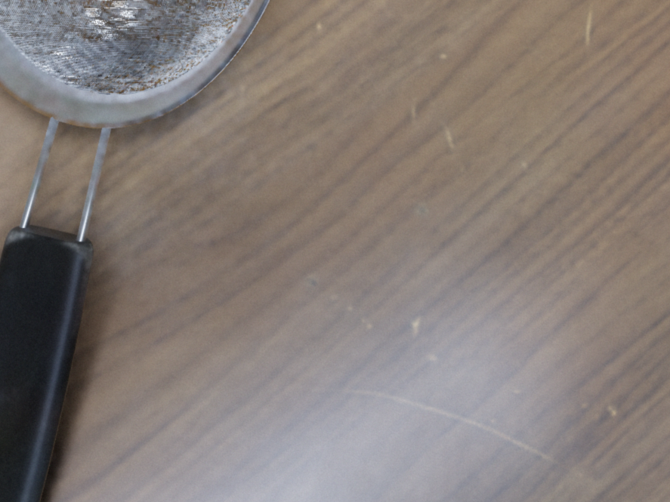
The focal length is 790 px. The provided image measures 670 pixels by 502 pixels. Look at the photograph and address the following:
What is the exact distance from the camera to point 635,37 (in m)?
0.292

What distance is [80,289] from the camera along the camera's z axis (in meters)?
0.228

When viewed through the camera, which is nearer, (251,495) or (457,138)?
(251,495)

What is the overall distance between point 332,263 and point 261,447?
6.5cm

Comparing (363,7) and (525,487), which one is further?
(363,7)

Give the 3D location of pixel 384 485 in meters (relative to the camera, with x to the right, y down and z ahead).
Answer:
(0.016, 0.076, 0.255)

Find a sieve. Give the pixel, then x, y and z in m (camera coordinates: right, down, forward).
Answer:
[42,355], at (-0.084, 0.030, 0.227)

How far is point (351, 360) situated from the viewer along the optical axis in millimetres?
261

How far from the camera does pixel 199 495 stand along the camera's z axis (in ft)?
0.815

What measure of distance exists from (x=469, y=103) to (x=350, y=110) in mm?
43

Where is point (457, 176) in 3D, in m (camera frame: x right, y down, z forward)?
(0.043, -0.026, 0.276)

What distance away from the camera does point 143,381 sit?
0.253m

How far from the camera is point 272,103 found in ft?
0.898

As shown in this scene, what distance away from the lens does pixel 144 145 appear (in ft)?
0.875

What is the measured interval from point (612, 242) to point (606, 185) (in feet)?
0.068

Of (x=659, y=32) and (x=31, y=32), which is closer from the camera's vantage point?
(x=31, y=32)

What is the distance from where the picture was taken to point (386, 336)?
263 mm

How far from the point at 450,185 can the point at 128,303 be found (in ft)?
0.379
